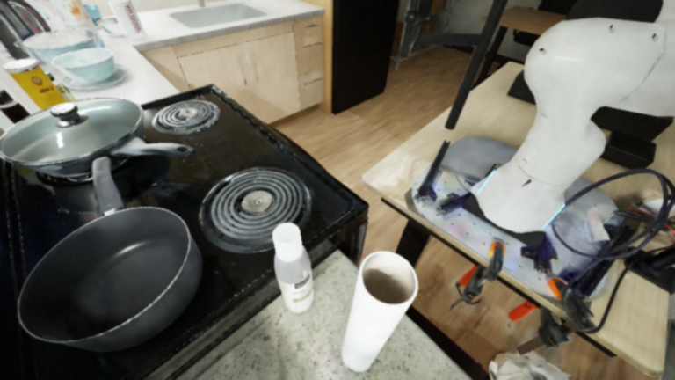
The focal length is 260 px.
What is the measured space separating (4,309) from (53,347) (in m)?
0.107

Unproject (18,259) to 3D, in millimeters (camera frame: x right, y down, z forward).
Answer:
(-552, 121, 443)

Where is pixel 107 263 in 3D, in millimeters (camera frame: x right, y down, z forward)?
(-384, 123, 429)

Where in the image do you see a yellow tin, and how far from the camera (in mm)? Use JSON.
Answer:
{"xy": [30, 68], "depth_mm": 680}

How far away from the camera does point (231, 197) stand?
0.551 meters

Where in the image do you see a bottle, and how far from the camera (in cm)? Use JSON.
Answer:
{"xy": [293, 295], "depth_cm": 39.1}

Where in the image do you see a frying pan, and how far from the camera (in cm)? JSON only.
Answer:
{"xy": [127, 146], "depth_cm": 56.9}

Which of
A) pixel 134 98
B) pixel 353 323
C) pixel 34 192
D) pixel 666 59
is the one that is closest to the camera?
pixel 353 323

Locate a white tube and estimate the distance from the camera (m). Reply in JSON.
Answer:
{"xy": [373, 324], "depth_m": 0.226}

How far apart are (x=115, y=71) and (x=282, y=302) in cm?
124.6

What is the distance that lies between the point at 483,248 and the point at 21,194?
1.024 m

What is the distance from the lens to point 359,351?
0.307 meters

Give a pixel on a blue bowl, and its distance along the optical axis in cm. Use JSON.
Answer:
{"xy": [49, 44], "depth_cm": 109.7}

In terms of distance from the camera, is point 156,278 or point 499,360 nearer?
point 156,278

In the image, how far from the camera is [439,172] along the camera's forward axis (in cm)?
75.9

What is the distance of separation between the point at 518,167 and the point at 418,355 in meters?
0.402

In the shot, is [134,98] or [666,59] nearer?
[666,59]

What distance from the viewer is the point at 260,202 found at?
0.546 meters

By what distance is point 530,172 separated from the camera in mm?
494

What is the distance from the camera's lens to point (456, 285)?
1387mm

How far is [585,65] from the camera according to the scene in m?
0.350

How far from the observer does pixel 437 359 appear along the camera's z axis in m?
0.410

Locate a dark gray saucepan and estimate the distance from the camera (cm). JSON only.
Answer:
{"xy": [95, 298], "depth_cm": 39.4}
